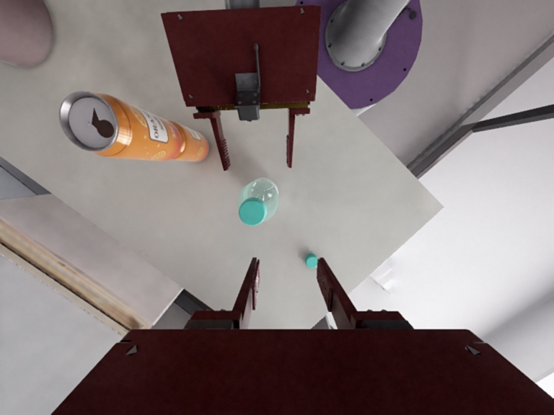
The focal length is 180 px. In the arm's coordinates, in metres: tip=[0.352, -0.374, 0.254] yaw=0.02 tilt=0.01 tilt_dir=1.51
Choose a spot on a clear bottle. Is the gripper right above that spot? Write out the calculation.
Clear bottle: pixel (267, 192)
Spot straight below the gripper: (281, 208)
Error right in the image: about -0.024 m
Error up in the image: about 0.061 m
Image right, in the arm's axes = (cos(yaw), sin(yaw)) = (cos(0.02), sin(0.02)) = (1.000, 0.020)
Image up, in the arm's axes = (-sin(yaw), cos(yaw)) = (-0.020, 1.000)
Move = error right * image right + error up * image up = -0.024 * (1.000, 0.020) + 0.061 * (-0.020, 1.000) = (-0.025, 0.061) m
Target = tip + move = (0.352, -0.374) + (-0.025, 0.061) = (0.327, -0.313) m
Distance to move = sqrt((-0.025)^2 + 0.061^2) = 0.066 m
Lined up (within 0.02 m)? 0.066 >= 0.02, so no
